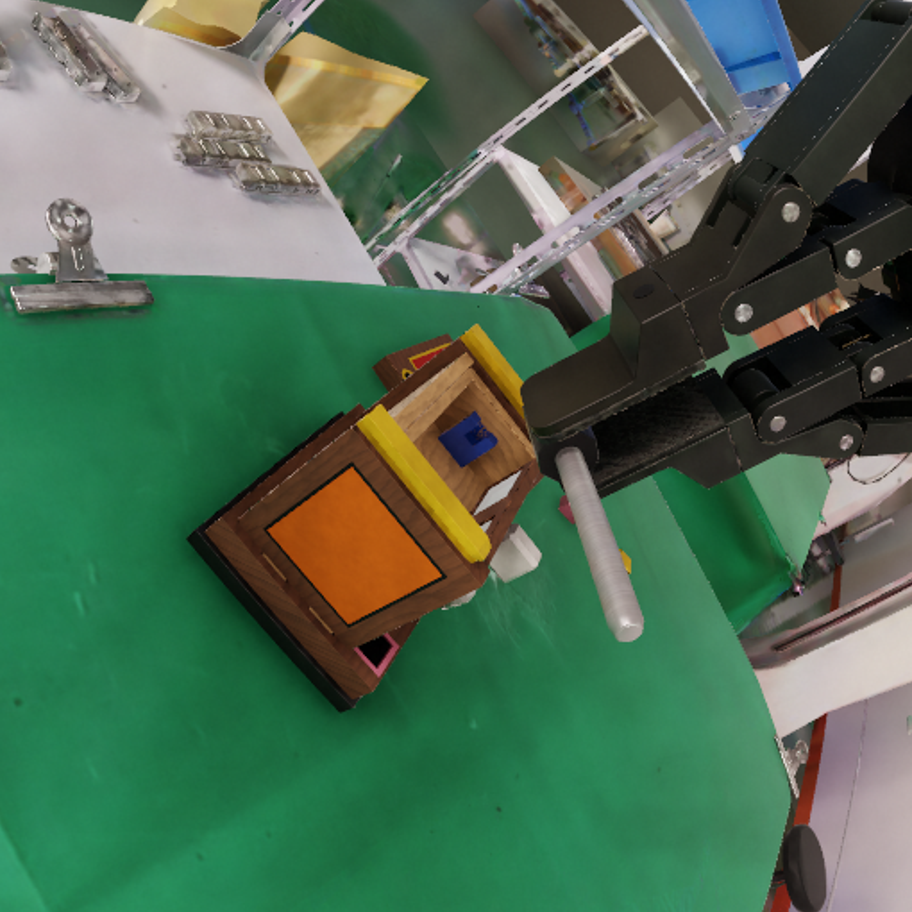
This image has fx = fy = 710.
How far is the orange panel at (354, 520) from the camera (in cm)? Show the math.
True span ≈ 7.0 cm
Edges: (307, 461), (428, 612)
Span in the image = sqrt((428 - 307)^2 + (612 - 461)^2) = 193 px
Depth = focal length * true span / span in the image = 710 * 7.0 / 193 = 25.8 cm
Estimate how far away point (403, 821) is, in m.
0.291
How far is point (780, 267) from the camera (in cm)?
12.0
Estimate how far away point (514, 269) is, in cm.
66.6
